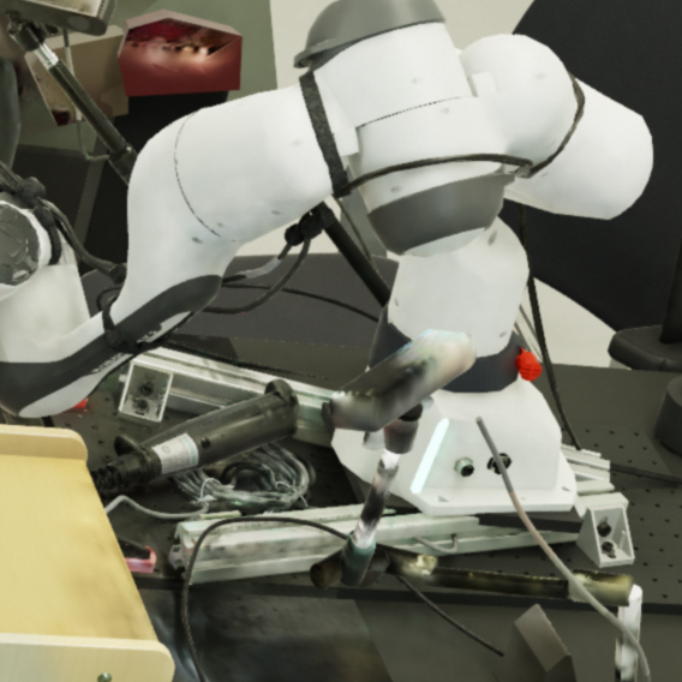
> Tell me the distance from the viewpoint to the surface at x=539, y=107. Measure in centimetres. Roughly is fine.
331 centimeters.
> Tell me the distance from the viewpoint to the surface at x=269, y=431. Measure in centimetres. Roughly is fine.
374 centimeters.
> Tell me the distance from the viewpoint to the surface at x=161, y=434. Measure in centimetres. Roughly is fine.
370 centimeters.
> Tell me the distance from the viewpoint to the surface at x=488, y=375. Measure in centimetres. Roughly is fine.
367 centimeters.
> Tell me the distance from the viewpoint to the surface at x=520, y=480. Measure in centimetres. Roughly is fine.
374 centimeters.
